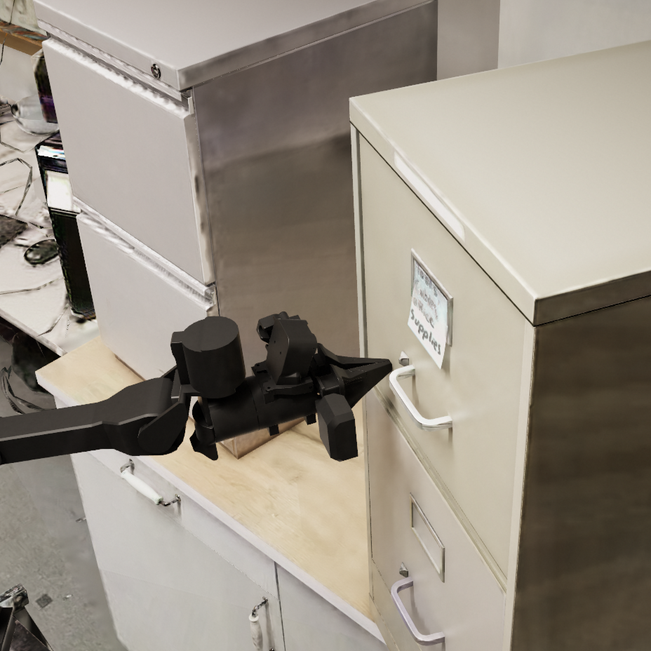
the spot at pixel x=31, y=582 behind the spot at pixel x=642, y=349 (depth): 1.9 meters
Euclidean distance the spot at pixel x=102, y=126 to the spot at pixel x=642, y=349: 1.0 meters
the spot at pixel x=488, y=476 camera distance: 1.0 meters
